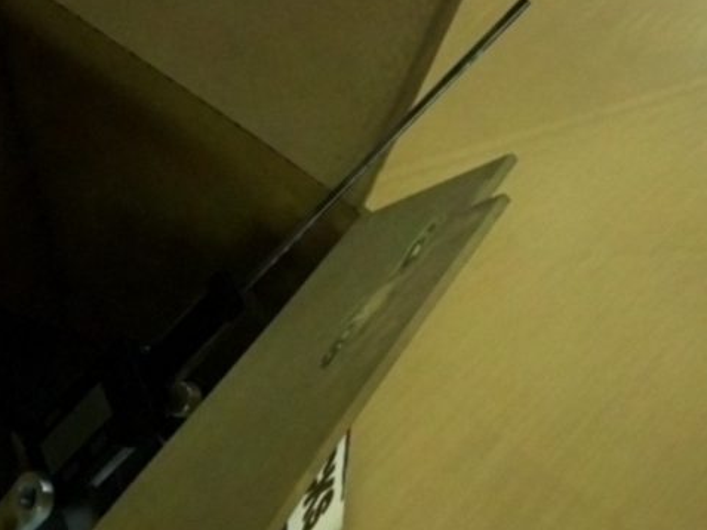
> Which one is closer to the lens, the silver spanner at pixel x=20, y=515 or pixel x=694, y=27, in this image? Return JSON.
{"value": "silver spanner at pixel x=20, y=515"}
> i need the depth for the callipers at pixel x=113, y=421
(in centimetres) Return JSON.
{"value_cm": 38.2}
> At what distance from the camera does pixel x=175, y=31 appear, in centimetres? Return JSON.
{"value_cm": 37.3}
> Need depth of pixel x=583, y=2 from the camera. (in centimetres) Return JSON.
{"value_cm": 73.5}
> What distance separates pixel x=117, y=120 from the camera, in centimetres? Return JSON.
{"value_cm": 41.4}
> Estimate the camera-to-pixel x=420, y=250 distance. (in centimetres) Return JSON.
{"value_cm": 27.2}
